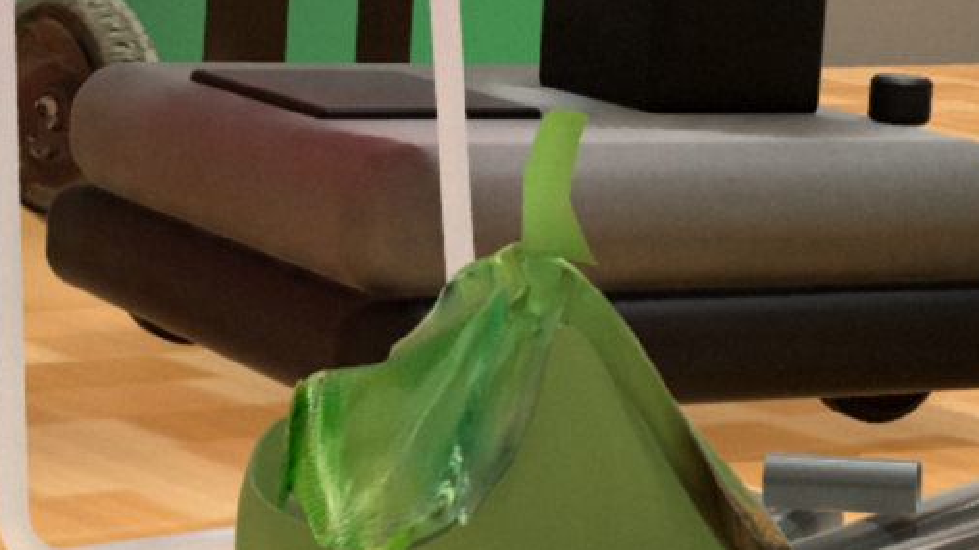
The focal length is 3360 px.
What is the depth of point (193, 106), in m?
2.09
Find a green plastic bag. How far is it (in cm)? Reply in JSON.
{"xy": [518, 333], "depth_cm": 147.8}
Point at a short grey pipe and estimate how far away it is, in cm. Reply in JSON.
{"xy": [829, 493], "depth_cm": 172.7}
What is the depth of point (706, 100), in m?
2.14
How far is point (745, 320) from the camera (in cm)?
198.8
